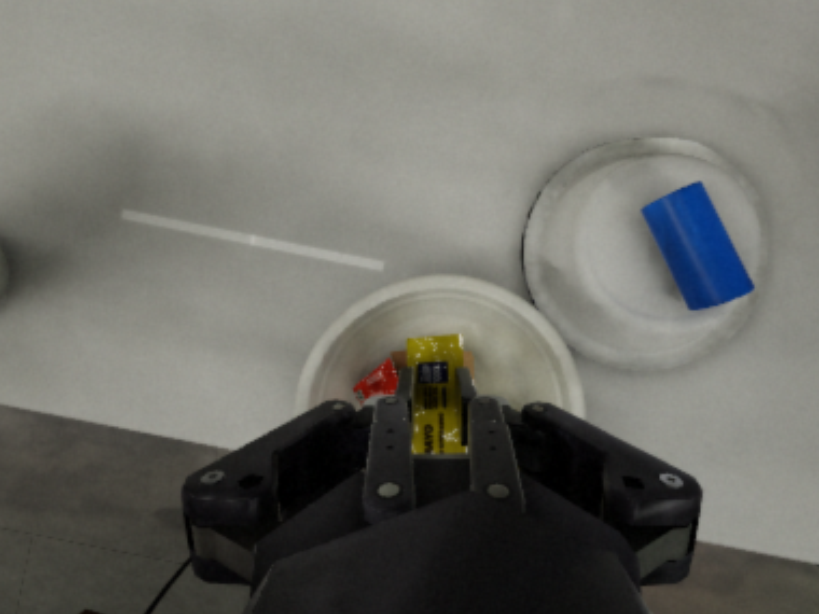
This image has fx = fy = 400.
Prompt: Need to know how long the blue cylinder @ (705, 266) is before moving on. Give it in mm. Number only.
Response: 60

